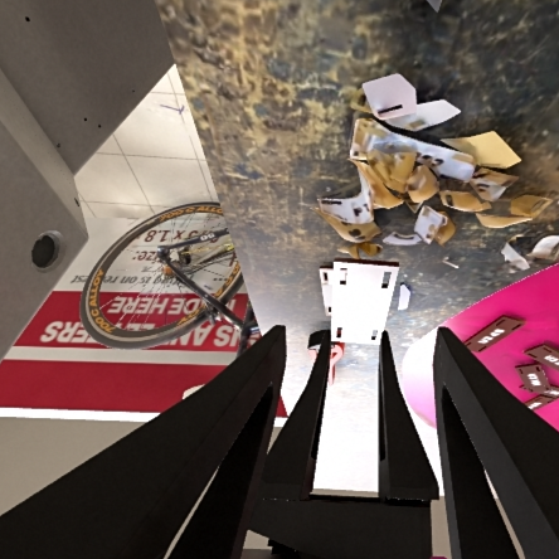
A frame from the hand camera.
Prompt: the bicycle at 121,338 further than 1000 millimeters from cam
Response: yes

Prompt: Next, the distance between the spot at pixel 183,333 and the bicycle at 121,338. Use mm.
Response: 221 millimeters

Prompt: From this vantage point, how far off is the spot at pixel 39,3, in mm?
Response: 355 millimeters, roughly.

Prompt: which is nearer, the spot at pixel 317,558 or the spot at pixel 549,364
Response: It's the spot at pixel 317,558.

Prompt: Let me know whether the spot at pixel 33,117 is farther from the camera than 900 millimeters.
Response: no

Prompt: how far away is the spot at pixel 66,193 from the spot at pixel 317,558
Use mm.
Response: About 333 millimeters, straight-line.

